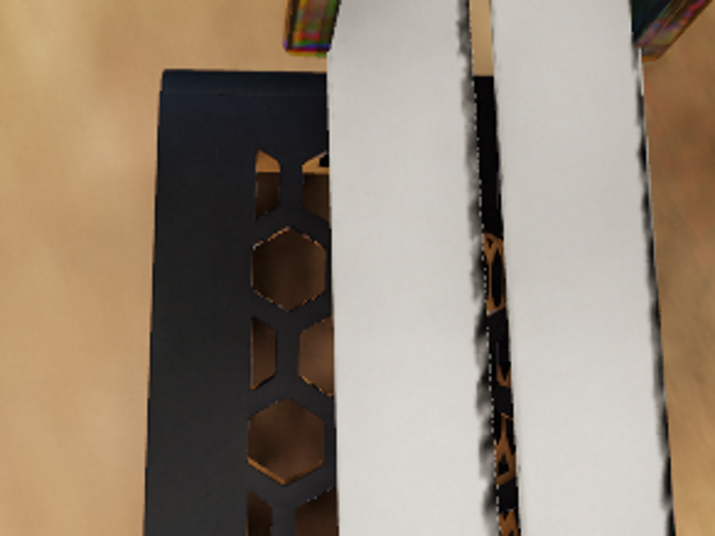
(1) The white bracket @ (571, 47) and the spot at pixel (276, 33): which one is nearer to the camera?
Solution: The white bracket @ (571, 47).
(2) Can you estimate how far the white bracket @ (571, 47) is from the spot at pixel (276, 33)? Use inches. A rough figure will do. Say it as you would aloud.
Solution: Eight inches.
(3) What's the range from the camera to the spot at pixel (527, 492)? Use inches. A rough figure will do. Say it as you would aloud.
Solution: Six inches.
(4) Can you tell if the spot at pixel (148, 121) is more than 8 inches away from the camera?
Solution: Yes.
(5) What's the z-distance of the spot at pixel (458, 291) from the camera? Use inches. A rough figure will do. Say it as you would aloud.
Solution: Six inches.
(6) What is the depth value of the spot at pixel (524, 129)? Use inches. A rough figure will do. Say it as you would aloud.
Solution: Six inches.
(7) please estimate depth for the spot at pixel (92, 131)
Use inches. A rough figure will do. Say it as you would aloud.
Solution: Fourteen inches.
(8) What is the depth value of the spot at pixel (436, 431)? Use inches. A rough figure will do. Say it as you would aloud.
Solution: Six inches.
